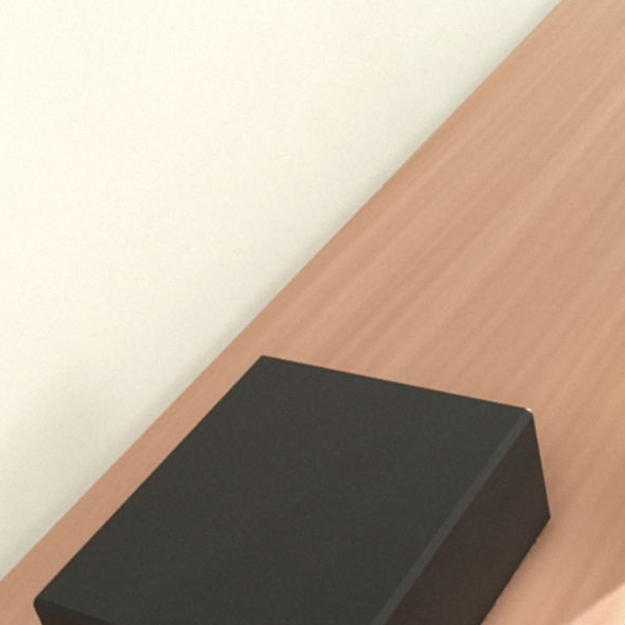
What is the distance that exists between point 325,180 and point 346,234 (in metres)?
0.03

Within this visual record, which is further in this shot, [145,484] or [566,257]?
[566,257]

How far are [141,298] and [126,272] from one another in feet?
0.04

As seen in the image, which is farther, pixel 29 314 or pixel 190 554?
pixel 29 314

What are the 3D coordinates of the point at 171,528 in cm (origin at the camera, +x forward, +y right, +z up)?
(42.6, -4.1, -6.2)

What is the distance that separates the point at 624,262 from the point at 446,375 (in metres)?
0.09

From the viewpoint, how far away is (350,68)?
0.64 meters

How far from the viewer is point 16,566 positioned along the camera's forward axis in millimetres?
497

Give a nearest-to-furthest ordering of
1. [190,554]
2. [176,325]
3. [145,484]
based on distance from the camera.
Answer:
[190,554] < [145,484] < [176,325]

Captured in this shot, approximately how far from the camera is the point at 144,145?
1.765ft

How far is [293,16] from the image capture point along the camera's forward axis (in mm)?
602

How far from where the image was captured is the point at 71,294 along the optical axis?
518 mm

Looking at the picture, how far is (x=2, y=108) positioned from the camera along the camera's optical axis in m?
0.48

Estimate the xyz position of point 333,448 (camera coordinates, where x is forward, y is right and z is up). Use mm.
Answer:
(440, 6, -40)

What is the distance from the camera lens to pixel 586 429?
492 mm

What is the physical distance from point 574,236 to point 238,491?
0.22 metres

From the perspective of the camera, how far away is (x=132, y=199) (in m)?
0.54
